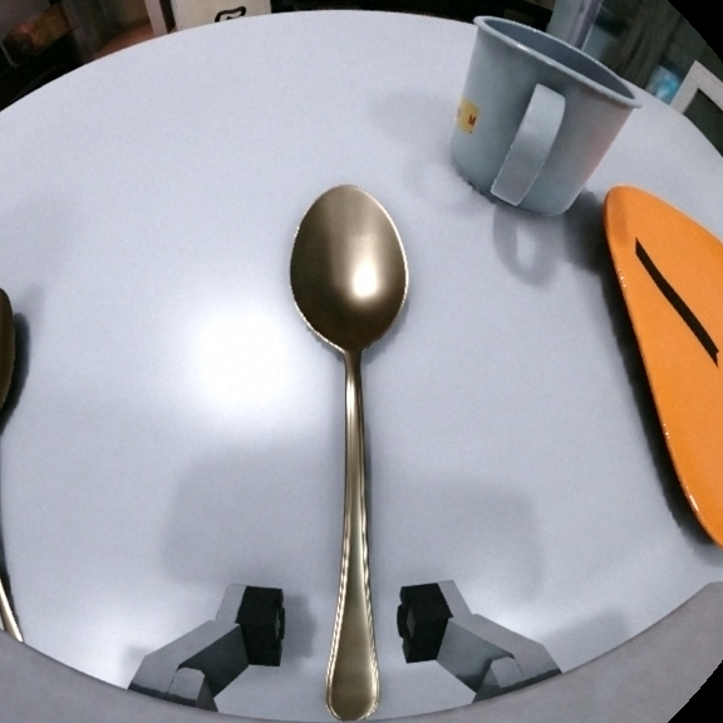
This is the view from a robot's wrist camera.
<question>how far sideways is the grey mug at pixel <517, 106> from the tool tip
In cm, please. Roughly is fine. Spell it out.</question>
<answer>eight centimetres to the right</answer>
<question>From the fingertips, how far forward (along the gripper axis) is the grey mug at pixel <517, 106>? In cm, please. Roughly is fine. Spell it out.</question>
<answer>three centimetres</answer>
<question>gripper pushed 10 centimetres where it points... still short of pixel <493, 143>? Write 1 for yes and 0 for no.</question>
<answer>0</answer>
